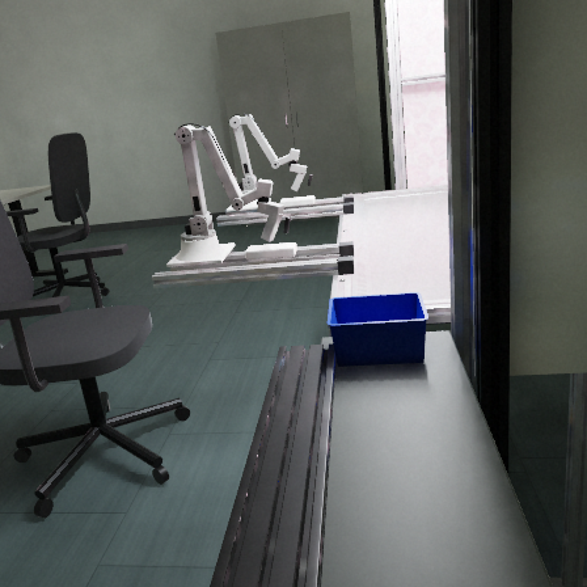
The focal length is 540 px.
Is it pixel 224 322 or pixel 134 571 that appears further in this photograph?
pixel 224 322

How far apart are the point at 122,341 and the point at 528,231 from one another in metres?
1.290

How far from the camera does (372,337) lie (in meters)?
0.798

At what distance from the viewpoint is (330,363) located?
795 millimetres

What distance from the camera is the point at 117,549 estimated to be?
4.992 ft

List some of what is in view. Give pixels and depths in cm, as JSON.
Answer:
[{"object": "blue bin", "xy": [392, 338], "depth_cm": 79.6}]

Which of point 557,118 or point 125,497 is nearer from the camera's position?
point 557,118

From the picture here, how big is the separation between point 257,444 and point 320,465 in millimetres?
85

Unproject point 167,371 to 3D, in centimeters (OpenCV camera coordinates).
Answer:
(-59.7, 36.6, 252.9)

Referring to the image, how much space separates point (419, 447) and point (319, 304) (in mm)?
2498

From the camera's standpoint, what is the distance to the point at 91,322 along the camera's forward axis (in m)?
1.874

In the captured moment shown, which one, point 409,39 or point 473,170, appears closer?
point 473,170

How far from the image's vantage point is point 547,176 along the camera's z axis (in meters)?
0.737

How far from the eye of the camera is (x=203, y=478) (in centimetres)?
177.1

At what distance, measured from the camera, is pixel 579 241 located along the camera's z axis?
76.3 centimetres

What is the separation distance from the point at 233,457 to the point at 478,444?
136.4cm

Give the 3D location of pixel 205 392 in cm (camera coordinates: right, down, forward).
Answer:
(-38.0, 42.1, 230.3)

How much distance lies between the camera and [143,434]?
2.052 m
